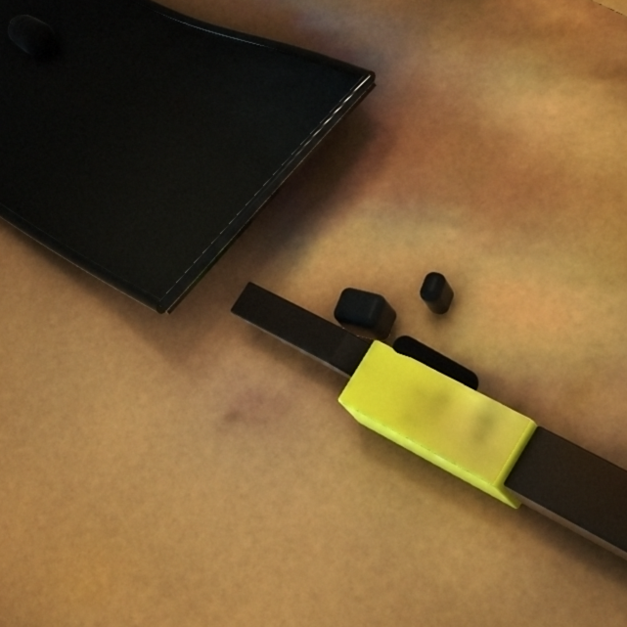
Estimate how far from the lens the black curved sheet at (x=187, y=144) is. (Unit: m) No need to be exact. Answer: approx. 0.50 metres
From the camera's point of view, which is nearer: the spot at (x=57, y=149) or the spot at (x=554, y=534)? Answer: the spot at (x=554, y=534)
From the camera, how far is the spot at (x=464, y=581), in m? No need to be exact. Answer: approx. 0.41 metres
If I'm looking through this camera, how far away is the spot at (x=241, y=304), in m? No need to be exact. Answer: approx. 0.46 metres
